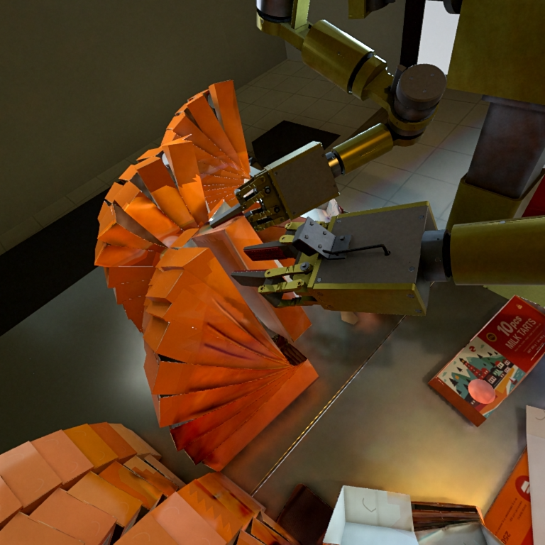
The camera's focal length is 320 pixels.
Prompt: Checking: how far is the point at column 360, row 303 from my camera right now?
Options: 168 mm | 455 mm | 277 mm
Response: 277 mm

Prompt: What's the 3D distance the box near column 515, row 339 to the point at column 345, row 493?
Options: 404 mm | 858 mm | 589 mm | 1249 mm
Response: 404 mm

Prompt: What's the depth to the box near column 515, row 339?
Options: 334 mm | 575 mm
Response: 575 mm

Prompt: What's the depth of the point at column 43, row 426 in this frame?
Options: 718 mm | 219 mm | 396 mm
Response: 718 mm

